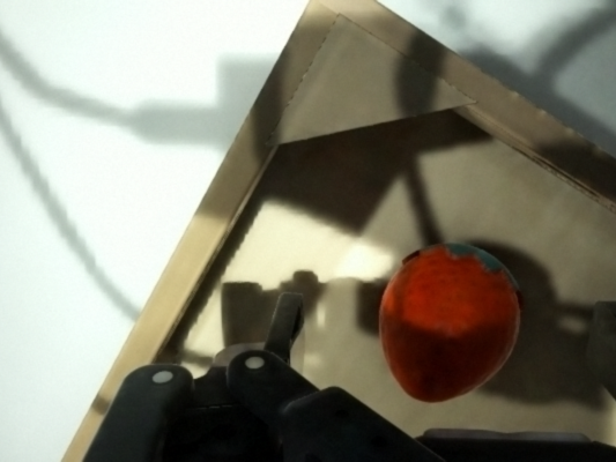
1. distance camera the red toy fruit at column 427, row 352
[A] 220 millimetres
[B] 147 millimetres
B
2. Next: the surface at column 305, row 437 or the surface at column 105, row 223, which is closer to the camera?
[A] the surface at column 305, row 437
[B] the surface at column 105, row 223
A
3. Say whether the surface at column 343, row 238 is located less than 320 millimetres from the camera that shot this.
[A] No
[B] Yes
B
4. camera to the surface at column 329, row 312 distance pls
[A] 93 millimetres
[B] 189 millimetres
B
